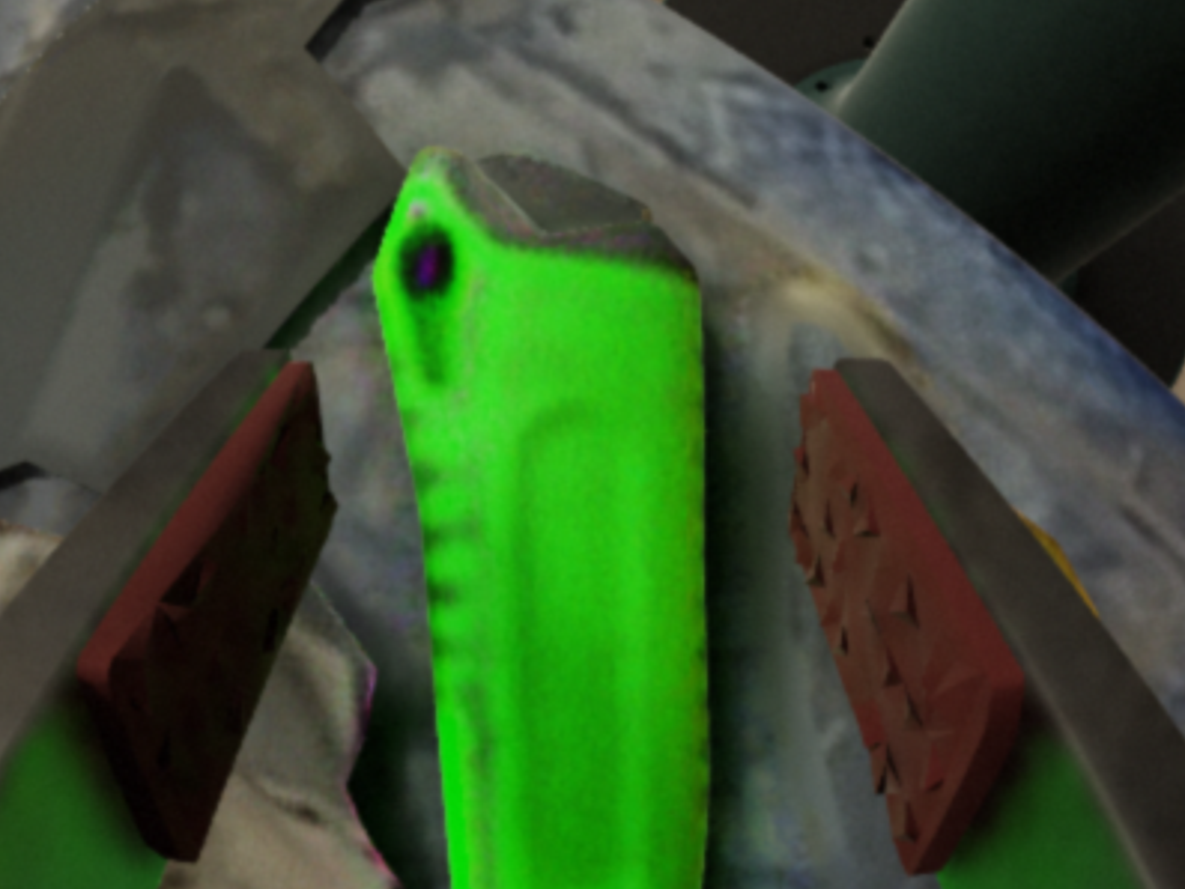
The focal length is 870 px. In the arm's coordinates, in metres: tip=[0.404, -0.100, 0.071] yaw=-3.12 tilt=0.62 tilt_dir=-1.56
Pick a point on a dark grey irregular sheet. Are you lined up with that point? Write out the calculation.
Dark grey irregular sheet: pixel (43, 296)
Spot straight below the gripper: (561, 461)
Offset right in the image ≈ -0.074 m
Offset up in the image ≈ 0.023 m
Image right, in the arm's axes = (cos(yaw), sin(yaw)) = (cos(-3.12), sin(-3.12)) = (-1.000, -0.022)
Image up, in the arm's axes = (-sin(yaw), cos(yaw)) = (0.022, -1.000)
Move = offset right × image right + offset up × image up = -0.074 × (-1.000, -0.022) + 0.023 × (0.022, -1.000) = (0.075, -0.021) m
Target = tip + move = (0.404, -0.100) + (0.075, -0.021) = (0.479, -0.121) m
Length of the move = √(0.075² + (-0.021)²) = 0.078 m
Lined up (within 0.02 m)? 0.078 ≥ 0.02, so no
